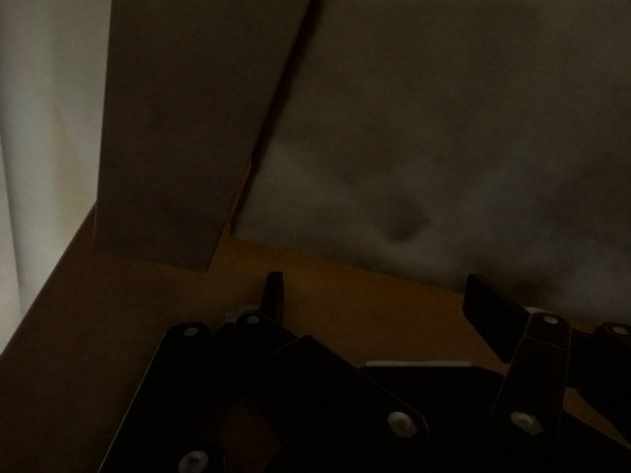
Looking down the gripper's axis, how far ahead of the tips is the surface at [290, 264]? Roughly 20 millimetres.
What's the camera's distance to the surface at [523, 266]? Roughly 190 millimetres.
Could you tell me how far to the left or right the surface at [523, 266] is from the fingers? 91 millimetres to the right, roughly.
Compute the distance along the gripper's forward axis from the finger tips to the surface at [307, 256]. Approximately 32 millimetres.
left or right of the jaws: the surface at [307, 256] I'd say left.
